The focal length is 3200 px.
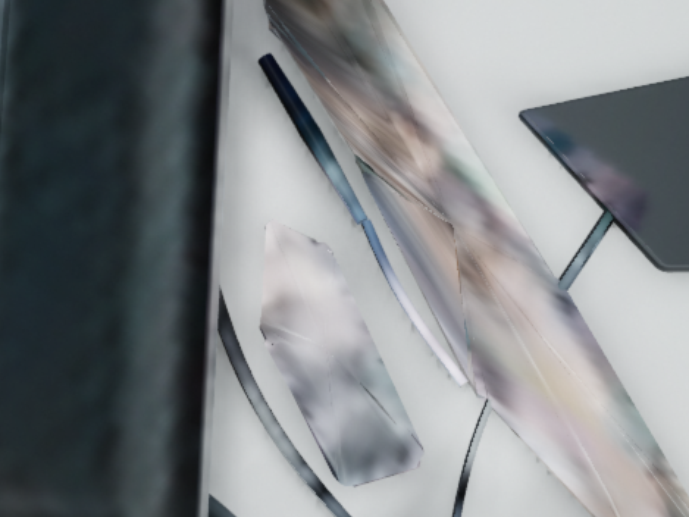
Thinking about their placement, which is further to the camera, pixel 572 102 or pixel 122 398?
pixel 572 102

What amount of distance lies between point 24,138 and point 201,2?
0.05m

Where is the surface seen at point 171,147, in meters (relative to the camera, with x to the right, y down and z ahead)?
(-0.039, -0.025, 0.727)

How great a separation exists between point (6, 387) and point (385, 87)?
130mm

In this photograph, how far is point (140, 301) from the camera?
71.5cm

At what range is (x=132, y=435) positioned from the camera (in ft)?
2.32

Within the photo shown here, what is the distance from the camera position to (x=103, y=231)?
720mm

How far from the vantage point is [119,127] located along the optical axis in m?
0.73

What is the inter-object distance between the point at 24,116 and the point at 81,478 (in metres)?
0.09

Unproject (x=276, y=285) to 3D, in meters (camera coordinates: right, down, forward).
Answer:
(-0.016, 0.006, 0.765)

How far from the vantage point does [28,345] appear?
0.71 m

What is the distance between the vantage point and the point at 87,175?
2.374 feet

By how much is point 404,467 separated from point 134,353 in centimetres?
7.9

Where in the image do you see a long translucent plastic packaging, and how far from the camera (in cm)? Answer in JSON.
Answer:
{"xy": [379, 80], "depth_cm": 77.9}

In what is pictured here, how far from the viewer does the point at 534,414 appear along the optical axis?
0.76 m

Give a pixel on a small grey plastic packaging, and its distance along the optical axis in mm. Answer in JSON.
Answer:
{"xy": [298, 317], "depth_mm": 762}

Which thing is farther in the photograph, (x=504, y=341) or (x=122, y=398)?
(x=504, y=341)

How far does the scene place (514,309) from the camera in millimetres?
762
